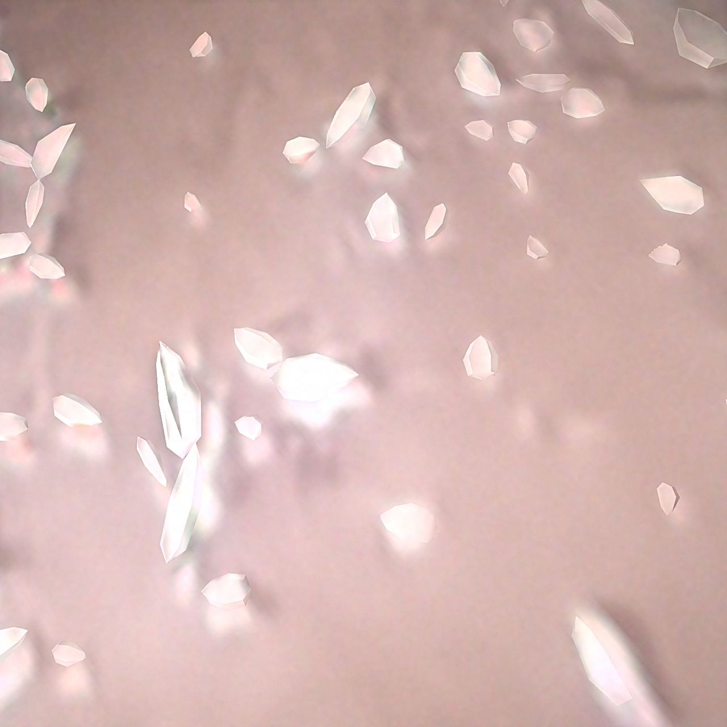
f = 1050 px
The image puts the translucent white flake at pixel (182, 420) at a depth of 0.253 m.
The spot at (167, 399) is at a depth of 0.256 m.
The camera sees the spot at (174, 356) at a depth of 0.259 m.
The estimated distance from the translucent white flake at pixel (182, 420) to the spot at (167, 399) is 0.007 m.
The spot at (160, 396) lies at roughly 0.258 m from the camera.
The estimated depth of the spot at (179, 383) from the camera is 0.256 m.
